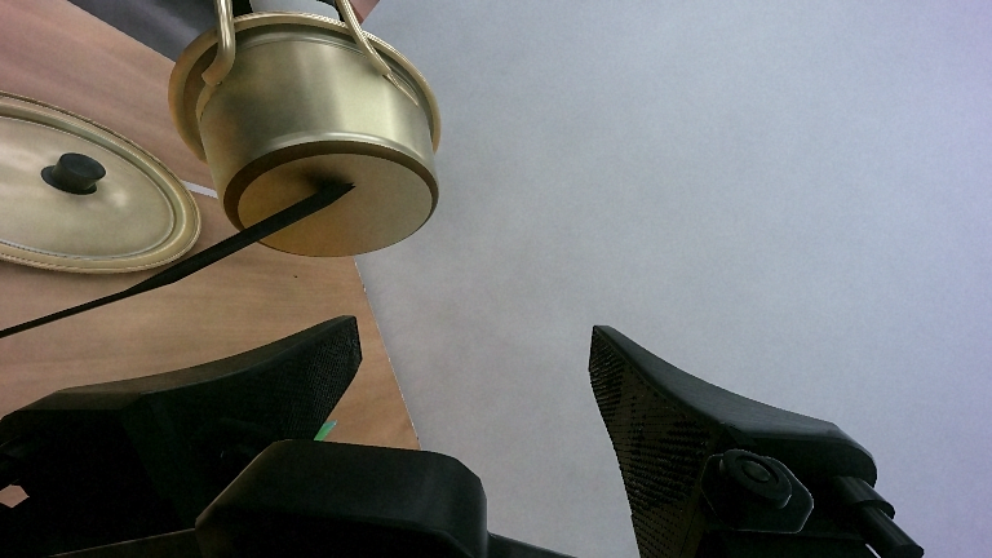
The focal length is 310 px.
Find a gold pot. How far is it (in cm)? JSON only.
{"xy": [265, 137], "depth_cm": 15.1}
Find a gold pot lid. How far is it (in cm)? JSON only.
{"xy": [113, 190], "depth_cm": 27.4}
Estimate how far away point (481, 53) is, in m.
0.45
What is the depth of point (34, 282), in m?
0.22
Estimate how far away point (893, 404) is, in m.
0.25
